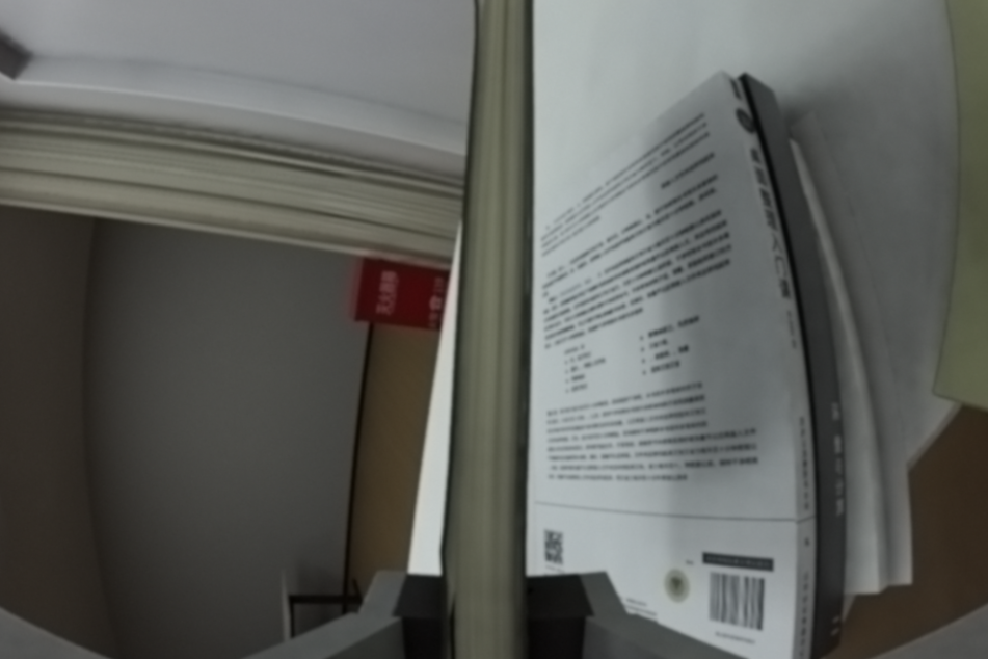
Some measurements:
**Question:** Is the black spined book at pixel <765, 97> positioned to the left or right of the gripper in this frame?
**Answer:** right

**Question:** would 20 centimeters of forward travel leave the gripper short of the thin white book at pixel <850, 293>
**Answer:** no

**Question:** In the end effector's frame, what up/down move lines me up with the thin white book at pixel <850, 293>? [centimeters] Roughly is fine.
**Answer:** up: 6 centimeters

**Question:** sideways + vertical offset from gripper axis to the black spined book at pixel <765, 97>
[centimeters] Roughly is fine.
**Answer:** right: 13 centimeters and up: 16 centimeters

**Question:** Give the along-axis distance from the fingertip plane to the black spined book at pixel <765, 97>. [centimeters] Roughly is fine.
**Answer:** 12 centimeters

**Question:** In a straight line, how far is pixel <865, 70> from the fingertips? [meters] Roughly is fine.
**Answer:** 0.26 meters

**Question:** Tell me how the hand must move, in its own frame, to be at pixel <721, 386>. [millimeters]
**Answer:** right: 93 millimeters, up: 25 millimeters and forward: 107 millimeters

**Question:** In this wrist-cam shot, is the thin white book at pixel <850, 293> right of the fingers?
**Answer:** yes

